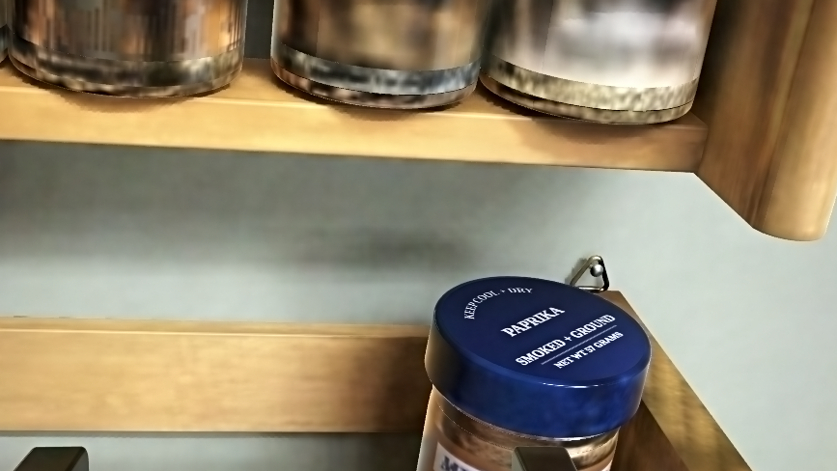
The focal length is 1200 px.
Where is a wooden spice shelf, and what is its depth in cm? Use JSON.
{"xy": [23, 390], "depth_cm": 31.3}
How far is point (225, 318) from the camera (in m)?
0.32
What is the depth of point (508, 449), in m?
0.26
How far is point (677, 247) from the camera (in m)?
0.34
